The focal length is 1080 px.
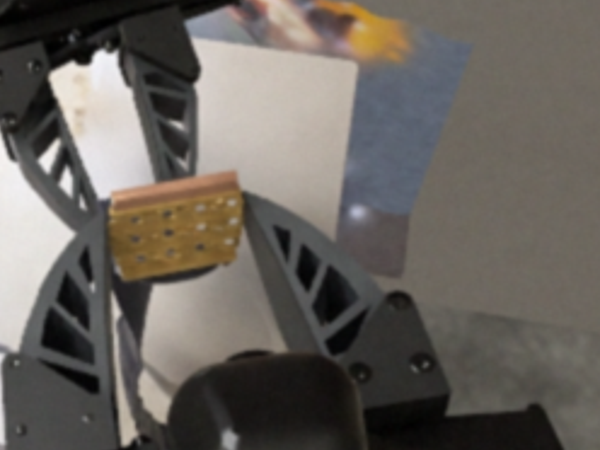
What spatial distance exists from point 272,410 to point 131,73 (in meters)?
0.292

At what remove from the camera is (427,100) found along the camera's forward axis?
3.540 feet

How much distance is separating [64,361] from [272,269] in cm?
6.4

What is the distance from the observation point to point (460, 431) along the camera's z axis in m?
0.254

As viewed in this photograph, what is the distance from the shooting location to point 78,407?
24.5cm

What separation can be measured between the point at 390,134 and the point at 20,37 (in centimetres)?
75.1

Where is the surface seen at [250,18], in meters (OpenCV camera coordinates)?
(-0.047, -0.196, 1.021)

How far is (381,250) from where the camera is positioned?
127.6cm

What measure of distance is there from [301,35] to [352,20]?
5.3 cm

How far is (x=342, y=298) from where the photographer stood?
291 millimetres

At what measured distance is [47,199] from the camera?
16.76 inches

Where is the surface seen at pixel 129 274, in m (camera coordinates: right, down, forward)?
(-0.051, 0.015, 0.318)

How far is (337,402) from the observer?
0.591 feet

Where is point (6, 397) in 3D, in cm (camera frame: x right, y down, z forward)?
(-6.8, 4.0, 24.6)

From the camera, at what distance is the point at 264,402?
0.178m

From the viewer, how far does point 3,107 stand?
0.410 metres

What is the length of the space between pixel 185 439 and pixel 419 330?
99 millimetres
